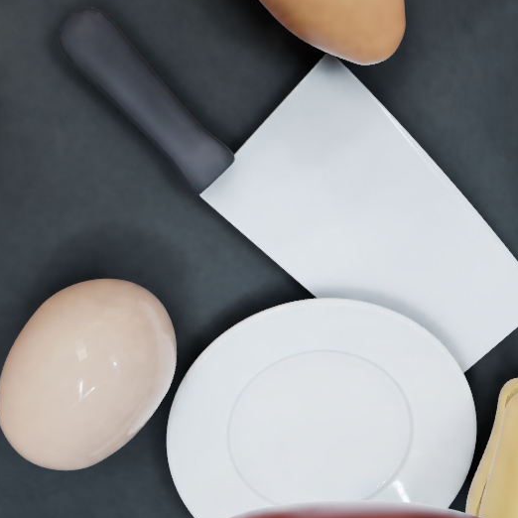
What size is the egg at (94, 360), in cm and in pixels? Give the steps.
Real size ≈ 5.6 cm
Edges: (23, 457), (148, 290)
Size in pixels = sqrt((148 - 23)^2 + (457 - 290)^2) = 209 px
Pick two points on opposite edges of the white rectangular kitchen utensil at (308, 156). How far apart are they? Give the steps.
Real size ≈ 5.3 cm
Edges: (235, 227), (373, 95)
Size in pixels = sqrt((373 - 235)^2 + (227 - 95)^2) = 191 px
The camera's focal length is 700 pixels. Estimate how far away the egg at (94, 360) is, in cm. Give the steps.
Distance from the camera = focal length * real size / size in pixels = 700 * 5.6 / 209 = 18.8 cm
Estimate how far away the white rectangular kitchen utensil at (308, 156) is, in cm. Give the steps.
Distance from the camera = focal length * real size / size in pixels = 700 * 5.3 / 191 = 19.4 cm
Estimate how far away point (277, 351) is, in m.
0.217
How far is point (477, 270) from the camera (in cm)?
21.4
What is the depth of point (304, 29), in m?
0.168
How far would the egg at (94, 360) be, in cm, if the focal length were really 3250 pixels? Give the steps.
Distance from the camera = focal length * real size / size in pixels = 3250 * 5.6 / 209 = 87.1 cm
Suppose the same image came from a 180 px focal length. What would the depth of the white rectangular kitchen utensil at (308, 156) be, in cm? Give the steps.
Distance from the camera = focal length * real size / size in pixels = 180 * 5.3 / 191 = 5.0 cm
